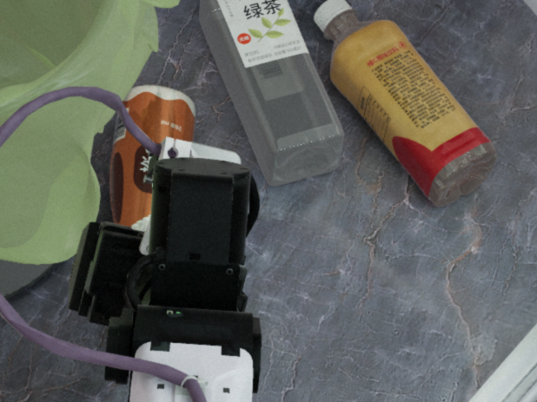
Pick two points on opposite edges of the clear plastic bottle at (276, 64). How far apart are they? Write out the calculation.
Real size ≈ 7.3 cm
Opposite edges: (226, 86), (308, 51)
Size in pixels = sqrt((308 - 226)^2 + (86 - 51)^2) = 89 px
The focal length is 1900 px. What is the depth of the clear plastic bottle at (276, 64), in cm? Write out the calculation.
Depth = focal length * real size / size in pixels = 1900 * 7.3 / 89 = 155.8 cm
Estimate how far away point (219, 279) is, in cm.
109.0
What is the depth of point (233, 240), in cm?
111.0
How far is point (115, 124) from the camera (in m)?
1.468
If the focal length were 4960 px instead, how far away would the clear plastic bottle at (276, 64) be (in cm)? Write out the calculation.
Depth = focal length * real size / size in pixels = 4960 * 7.3 / 89 = 406.8 cm
